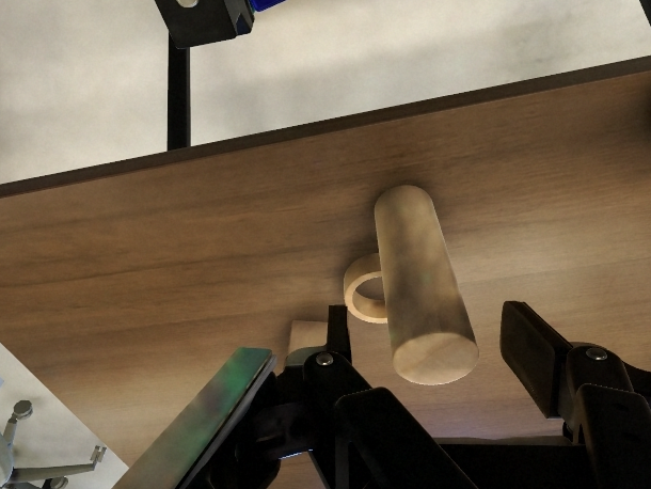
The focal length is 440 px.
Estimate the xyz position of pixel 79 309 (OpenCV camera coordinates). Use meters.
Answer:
(-0.150, 0.039, 0.274)

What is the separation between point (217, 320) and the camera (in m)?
0.279

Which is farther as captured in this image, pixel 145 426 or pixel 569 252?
pixel 145 426

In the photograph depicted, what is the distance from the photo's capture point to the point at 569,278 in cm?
25.1

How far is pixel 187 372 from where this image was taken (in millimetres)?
314

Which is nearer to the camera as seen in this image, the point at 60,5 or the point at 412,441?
the point at 412,441

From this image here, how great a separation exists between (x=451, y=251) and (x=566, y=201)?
0.200ft

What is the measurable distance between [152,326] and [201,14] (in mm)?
223

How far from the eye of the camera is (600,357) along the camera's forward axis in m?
0.112

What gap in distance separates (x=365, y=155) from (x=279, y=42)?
0.723 metres

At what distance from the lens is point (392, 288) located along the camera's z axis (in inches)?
6.64

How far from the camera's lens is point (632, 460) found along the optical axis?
0.241 feet

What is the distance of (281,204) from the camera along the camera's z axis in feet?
0.728

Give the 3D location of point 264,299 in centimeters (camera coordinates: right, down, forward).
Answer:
(-3.7, 3.2, 26.6)

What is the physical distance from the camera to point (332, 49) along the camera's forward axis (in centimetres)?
83.5

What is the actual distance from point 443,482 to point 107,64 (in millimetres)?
996

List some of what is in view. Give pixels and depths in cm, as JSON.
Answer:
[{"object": "wooden column", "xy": [417, 325], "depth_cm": 14.8}, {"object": "wooden ring", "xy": [353, 299], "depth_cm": 25.0}]

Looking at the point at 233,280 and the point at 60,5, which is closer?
the point at 233,280
